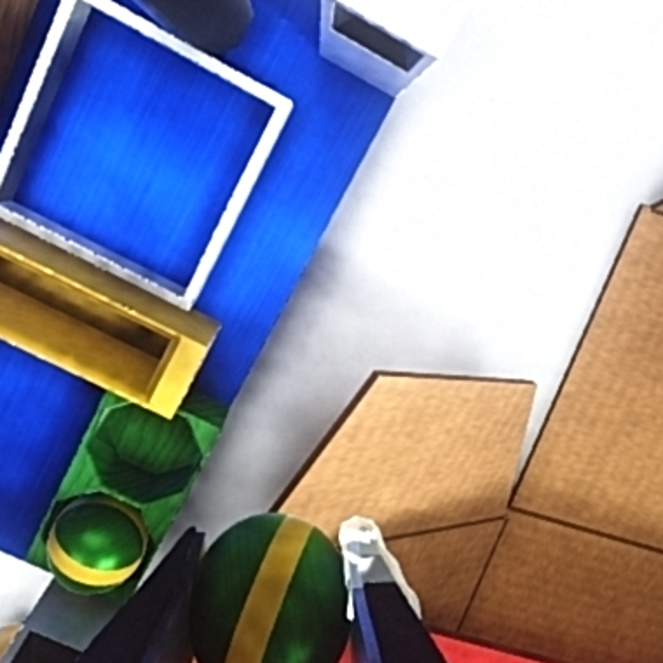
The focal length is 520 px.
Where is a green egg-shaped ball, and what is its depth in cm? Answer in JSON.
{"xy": [252, 642], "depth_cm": 7.5}
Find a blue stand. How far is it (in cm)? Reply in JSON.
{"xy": [63, 311], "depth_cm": 15.6}
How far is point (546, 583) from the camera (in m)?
0.20
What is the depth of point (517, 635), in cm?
20.7
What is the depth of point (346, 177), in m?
0.15
